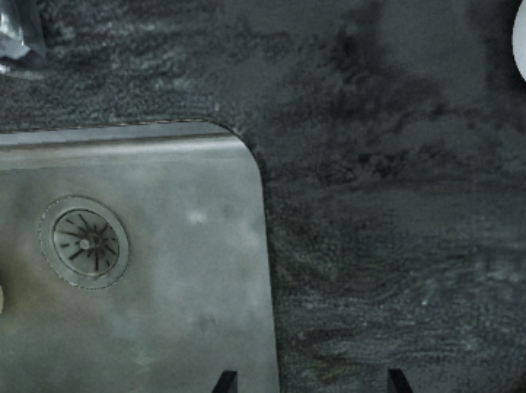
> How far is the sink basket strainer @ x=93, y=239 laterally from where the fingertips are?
left: 0.265 m
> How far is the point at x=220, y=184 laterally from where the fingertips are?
left: 0.096 m
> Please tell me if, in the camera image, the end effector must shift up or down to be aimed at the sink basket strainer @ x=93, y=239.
up
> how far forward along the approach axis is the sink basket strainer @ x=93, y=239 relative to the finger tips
0.255 m
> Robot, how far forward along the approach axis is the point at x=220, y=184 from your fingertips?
0.203 m
